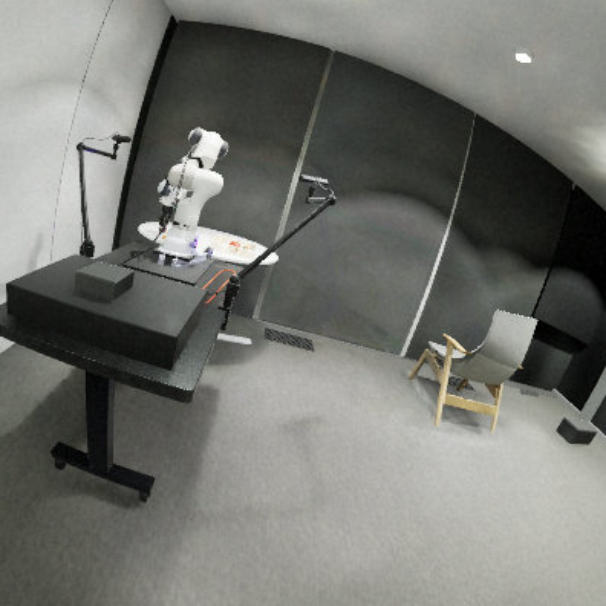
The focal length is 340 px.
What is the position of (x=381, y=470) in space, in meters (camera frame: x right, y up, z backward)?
(0.461, -0.916, -1.690)

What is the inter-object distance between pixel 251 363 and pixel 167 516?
55.69 inches

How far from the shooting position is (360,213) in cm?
294.0

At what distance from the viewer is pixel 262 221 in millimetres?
2875

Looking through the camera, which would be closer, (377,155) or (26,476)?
(26,476)

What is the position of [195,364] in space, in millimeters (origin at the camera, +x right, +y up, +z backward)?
(-254, -148, -765)

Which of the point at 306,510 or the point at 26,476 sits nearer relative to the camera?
the point at 26,476

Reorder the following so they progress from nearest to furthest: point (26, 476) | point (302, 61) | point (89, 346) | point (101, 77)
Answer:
point (89, 346) → point (26, 476) → point (101, 77) → point (302, 61)

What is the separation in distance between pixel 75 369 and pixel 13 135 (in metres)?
1.32

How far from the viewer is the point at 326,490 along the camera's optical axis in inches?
56.59

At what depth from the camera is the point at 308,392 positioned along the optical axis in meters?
2.25

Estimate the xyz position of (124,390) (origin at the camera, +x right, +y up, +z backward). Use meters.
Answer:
(-0.947, -0.475, -1.592)

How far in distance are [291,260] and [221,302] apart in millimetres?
1899

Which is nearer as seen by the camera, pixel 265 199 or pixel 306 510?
pixel 306 510

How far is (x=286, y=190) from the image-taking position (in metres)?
2.81

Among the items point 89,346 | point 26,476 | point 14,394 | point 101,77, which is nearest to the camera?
point 89,346

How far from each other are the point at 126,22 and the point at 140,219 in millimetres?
1754

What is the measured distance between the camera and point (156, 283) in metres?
0.92

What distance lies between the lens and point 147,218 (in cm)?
277.1

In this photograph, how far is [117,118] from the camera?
2.01m

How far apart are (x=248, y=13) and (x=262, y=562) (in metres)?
3.45

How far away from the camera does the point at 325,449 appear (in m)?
1.73

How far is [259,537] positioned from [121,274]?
1.07 m
